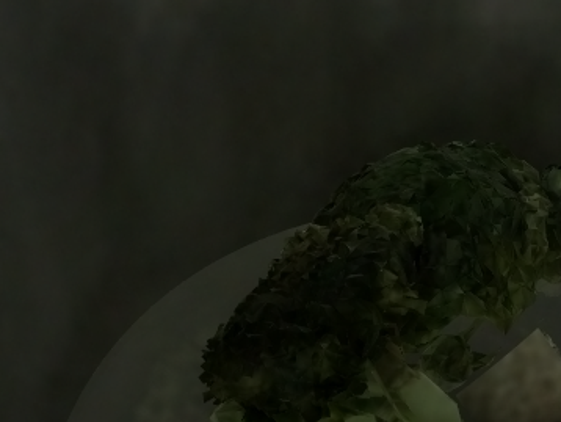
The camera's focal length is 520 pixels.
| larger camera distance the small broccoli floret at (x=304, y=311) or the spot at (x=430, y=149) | the spot at (x=430, y=149) |
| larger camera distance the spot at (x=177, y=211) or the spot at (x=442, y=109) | the spot at (x=442, y=109) |
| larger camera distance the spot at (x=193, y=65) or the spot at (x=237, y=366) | the spot at (x=193, y=65) |
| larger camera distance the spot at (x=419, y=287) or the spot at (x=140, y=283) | the spot at (x=140, y=283) |
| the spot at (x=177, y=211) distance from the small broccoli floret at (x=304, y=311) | 2.6 inches |
